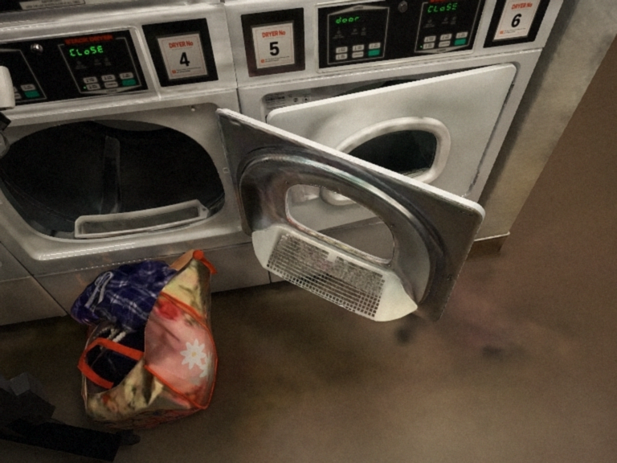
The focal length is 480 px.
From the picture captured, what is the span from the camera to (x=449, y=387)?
1556 mm

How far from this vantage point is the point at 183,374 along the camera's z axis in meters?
1.363

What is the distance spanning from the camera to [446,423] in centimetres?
149.4

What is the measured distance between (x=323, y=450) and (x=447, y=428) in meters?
0.387

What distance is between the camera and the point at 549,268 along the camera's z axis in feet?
5.892

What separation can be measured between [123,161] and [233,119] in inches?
34.75

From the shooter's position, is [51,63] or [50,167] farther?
[50,167]

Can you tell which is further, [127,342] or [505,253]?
[505,253]

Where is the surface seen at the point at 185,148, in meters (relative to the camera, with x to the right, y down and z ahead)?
(-0.452, -0.305, 1.777)

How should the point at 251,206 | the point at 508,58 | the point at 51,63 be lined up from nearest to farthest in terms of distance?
the point at 51,63, the point at 508,58, the point at 251,206

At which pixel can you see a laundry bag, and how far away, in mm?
(179, 361), 1353 mm

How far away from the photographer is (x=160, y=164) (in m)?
1.765

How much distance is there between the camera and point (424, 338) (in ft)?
5.420

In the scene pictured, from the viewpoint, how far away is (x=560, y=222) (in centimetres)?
191.5

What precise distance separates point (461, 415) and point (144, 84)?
1297 millimetres

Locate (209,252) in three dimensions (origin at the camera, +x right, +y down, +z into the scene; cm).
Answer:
(-30.3, 6.5, 147.9)

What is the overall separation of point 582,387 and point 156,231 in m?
1.412

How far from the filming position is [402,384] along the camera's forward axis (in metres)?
1.565
